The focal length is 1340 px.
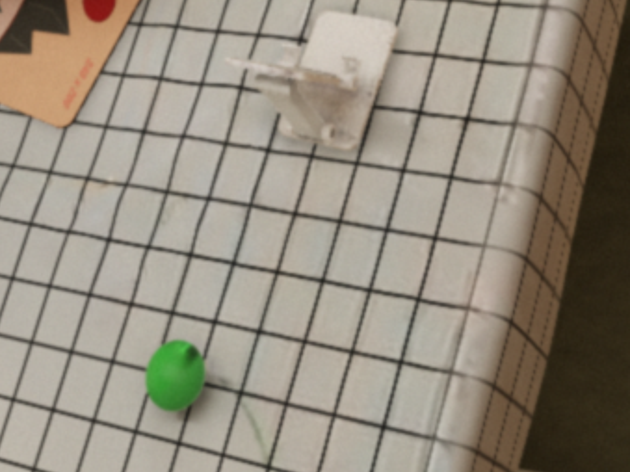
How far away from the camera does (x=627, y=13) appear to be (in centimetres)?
179.0

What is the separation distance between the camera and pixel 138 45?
3.696 feet

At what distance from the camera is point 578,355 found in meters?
1.66

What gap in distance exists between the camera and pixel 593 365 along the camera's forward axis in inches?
65.14

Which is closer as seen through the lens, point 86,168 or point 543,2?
point 543,2

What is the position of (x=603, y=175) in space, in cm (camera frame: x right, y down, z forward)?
(36.8, -7.7, 172.9)

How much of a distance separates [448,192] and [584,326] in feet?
2.42

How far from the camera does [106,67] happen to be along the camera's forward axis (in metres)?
1.13

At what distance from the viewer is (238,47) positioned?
3.573 feet

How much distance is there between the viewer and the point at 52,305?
1.07 meters

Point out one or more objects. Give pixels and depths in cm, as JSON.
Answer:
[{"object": "white phone stand", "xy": [342, 75], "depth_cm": 100.1}]

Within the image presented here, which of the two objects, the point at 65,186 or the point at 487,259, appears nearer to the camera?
the point at 487,259

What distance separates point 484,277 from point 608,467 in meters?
0.73

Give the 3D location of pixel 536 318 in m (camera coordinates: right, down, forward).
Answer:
(0.164, 0.061, 1.003)

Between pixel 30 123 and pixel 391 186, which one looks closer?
pixel 391 186

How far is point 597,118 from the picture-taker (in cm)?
109.0

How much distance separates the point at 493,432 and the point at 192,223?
28.4 centimetres

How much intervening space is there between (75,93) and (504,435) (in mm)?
456
